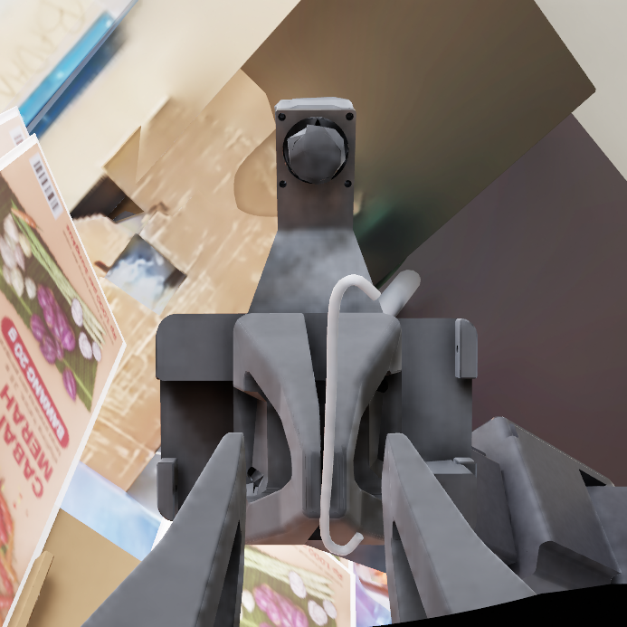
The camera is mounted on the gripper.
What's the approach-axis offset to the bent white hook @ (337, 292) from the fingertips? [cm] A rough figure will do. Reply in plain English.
The remaining forward travel before the fingers are even with the bent white hook @ (337, 292) is 1 cm.
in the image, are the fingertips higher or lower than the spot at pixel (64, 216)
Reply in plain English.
In the image, the fingertips appear lower than the spot at pixel (64, 216).
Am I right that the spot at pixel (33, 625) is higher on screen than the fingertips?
No.
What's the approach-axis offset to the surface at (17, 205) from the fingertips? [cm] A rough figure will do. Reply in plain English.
The remaining forward travel before the fingers are even with the surface at (17, 205) is 22 cm.
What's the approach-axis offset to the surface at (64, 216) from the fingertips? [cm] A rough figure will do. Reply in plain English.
The remaining forward travel before the fingers are even with the surface at (64, 216) is 26 cm.
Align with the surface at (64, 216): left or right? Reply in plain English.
To grasp the surface at (64, 216), the jaws have to slide left.
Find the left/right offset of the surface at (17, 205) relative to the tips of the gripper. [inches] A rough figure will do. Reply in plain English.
The TCP must translate sideways to align with the surface at (17, 205), by 5 in to the left.
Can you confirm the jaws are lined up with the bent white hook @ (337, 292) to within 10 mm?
no
